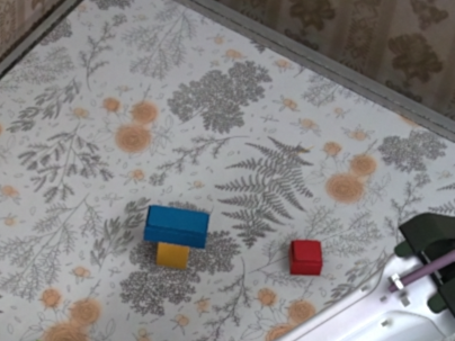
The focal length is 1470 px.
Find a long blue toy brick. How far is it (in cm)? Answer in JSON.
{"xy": [175, 232], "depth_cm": 149.1}
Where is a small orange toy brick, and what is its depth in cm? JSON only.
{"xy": [167, 254], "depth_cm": 152.1}
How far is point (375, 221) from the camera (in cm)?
158.3
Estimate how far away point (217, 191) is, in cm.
159.9
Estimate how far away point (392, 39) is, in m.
1.71
